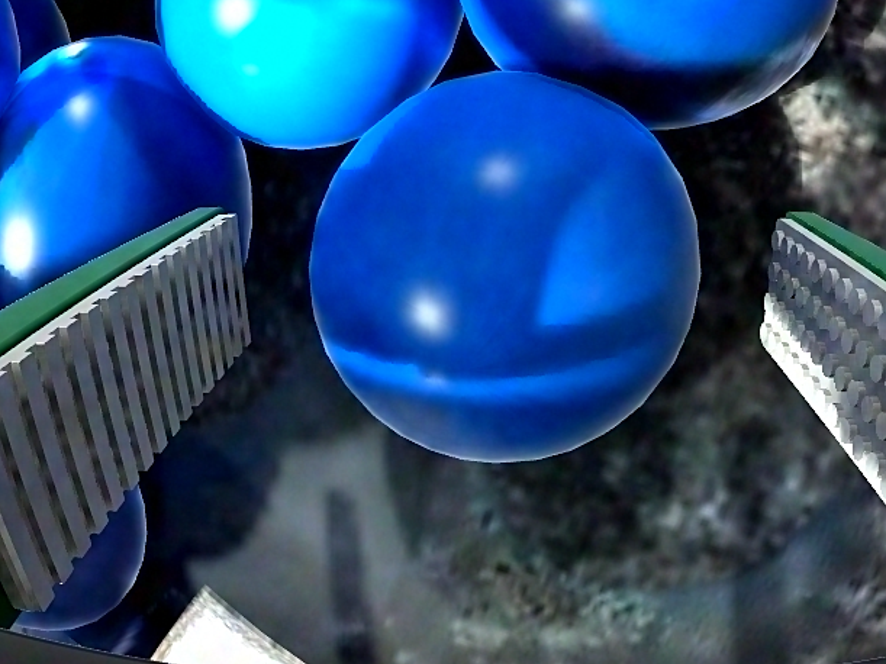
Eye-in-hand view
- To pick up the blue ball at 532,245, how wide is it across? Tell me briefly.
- It's about 5.8 centimeters across.
